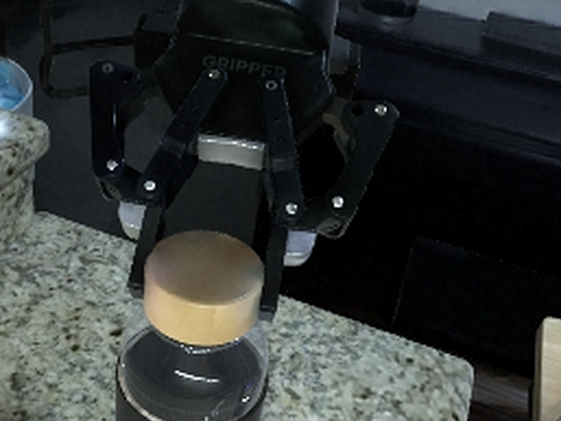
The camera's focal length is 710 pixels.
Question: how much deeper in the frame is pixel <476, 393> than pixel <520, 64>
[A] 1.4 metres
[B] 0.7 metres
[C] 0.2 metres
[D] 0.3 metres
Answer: D

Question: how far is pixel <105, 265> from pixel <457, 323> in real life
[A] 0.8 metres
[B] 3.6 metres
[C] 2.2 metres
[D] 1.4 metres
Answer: A

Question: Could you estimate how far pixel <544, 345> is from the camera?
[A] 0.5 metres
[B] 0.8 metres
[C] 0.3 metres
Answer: B

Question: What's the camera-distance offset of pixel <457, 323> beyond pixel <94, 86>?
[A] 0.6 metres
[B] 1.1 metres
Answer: B

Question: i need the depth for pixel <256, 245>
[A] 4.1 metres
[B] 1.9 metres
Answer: B

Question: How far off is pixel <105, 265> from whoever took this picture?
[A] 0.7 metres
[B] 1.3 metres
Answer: A

